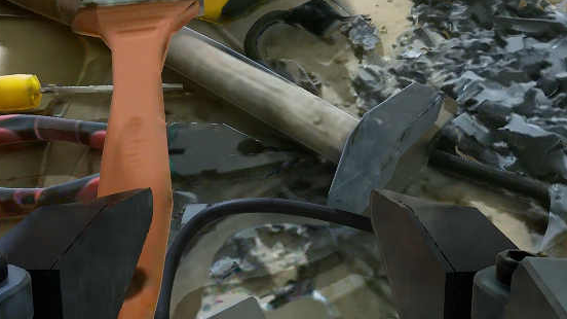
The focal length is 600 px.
the grey shard seen at column 564, row 203 forward separation from the fingertips along the tool axis: 149 mm.
the grey shard seen at column 564, row 203 sideways correction: 145 mm right.
required vertical gripper shift to the grey shard seen at column 564, row 203, wrist frame: 49 mm down.
jaws-to-spot at column 539, row 79 translation: 158 mm right, 4 mm up, 216 mm forward.
